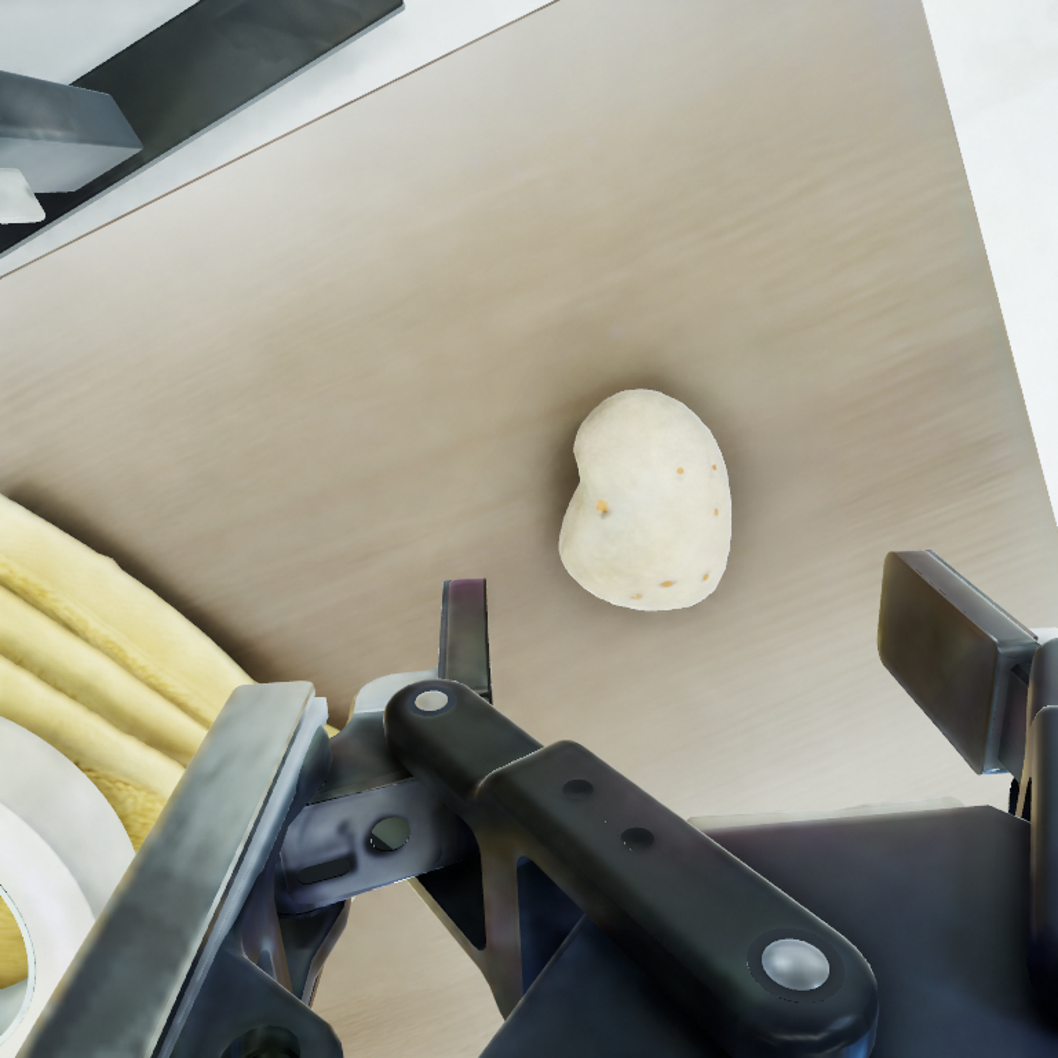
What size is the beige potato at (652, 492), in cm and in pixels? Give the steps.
Real size ~ 5.1 cm
Edge pixels: (634, 608), (668, 395)
Size in the image = sqrt((668 - 634)**2 + (608 - 395)**2) = 216 px
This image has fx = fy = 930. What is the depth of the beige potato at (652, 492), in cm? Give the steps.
Distance from the camera = focal length * real size / size in the image = 930 * 5.1 / 216 = 22.0 cm
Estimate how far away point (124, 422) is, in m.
0.23
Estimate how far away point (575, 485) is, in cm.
24.0
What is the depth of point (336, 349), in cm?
22.5
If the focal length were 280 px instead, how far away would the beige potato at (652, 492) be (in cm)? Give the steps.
Distance from the camera = focal length * real size / size in the image = 280 * 5.1 / 216 = 6.6 cm
